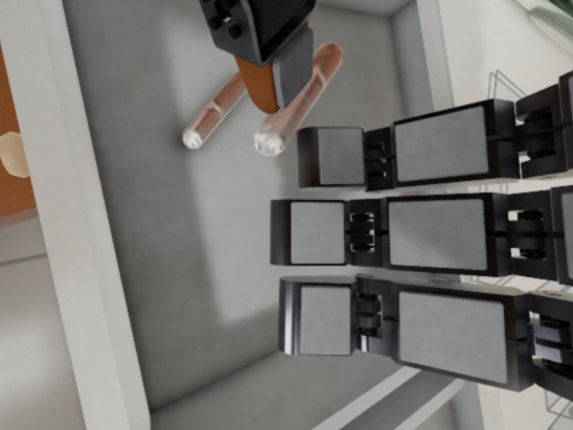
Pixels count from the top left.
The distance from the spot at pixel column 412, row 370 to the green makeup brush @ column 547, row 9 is 29.6 centimetres.
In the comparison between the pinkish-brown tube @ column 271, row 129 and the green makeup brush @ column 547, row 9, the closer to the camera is the pinkish-brown tube.
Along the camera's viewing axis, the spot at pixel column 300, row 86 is 11.5 centimetres out.
